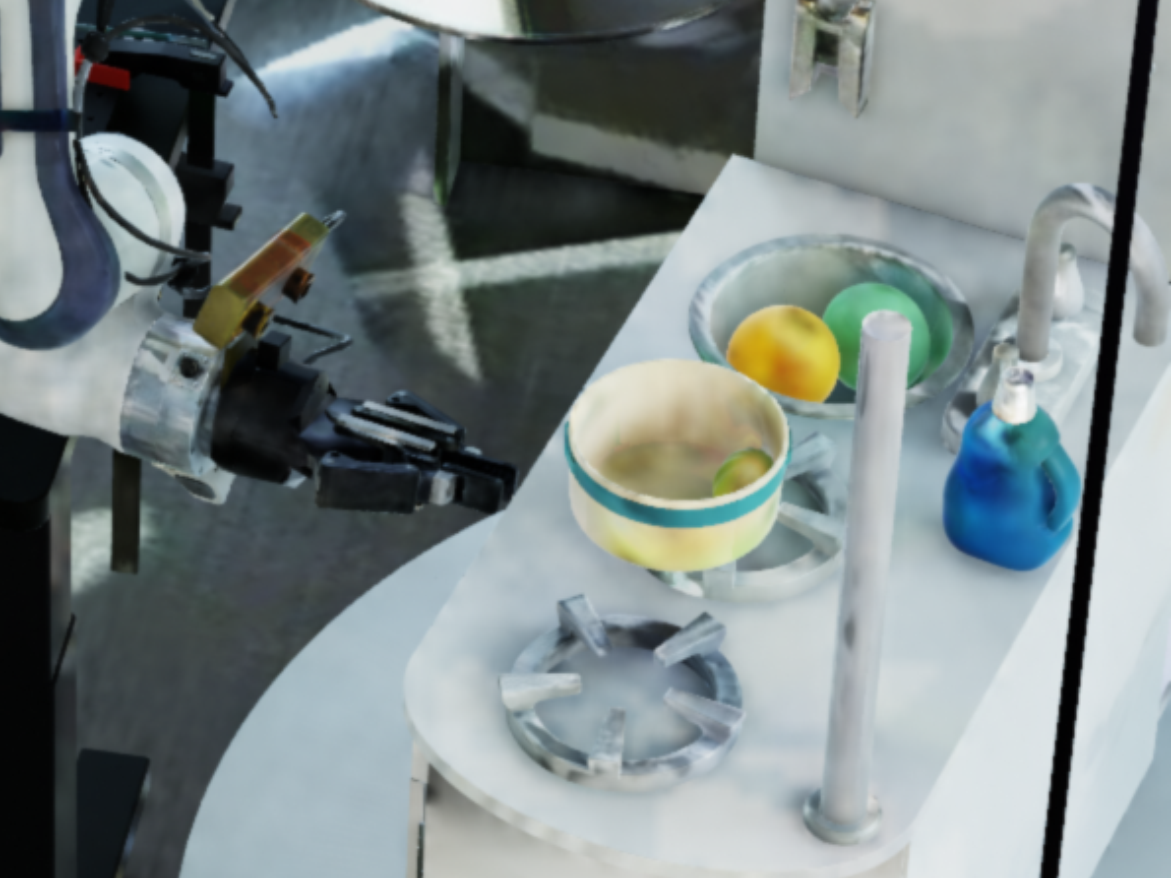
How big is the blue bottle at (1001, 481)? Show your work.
True size: about 7.5 cm
Edge pixels: (949, 468), (1078, 500)
Size in pixels = sqrt((1078 - 949)^2 + (500 - 468)^2) = 133 px
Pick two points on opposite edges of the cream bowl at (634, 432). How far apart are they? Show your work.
True size: about 12.2 cm
Edge pixels: (568, 464), (787, 464)
Size in pixels = 787 - 568 = 219 px
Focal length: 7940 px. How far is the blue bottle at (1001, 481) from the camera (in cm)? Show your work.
Distance = focal length * true size / size in pixels = 7940 * 7.5 / 133 = 447.7 cm
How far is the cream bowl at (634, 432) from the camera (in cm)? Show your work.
Distance = focal length * true size / size in pixels = 7940 * 12.2 / 219 = 442.3 cm
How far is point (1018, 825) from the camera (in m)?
4.615
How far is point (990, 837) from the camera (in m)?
4.552
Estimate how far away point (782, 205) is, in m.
4.742
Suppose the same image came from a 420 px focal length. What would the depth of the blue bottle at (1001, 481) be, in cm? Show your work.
Distance = focal length * true size / size in pixels = 420 * 7.5 / 133 = 23.7 cm
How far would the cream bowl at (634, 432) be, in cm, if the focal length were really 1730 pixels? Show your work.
Distance = focal length * true size / size in pixels = 1730 * 12.2 / 219 = 96.4 cm
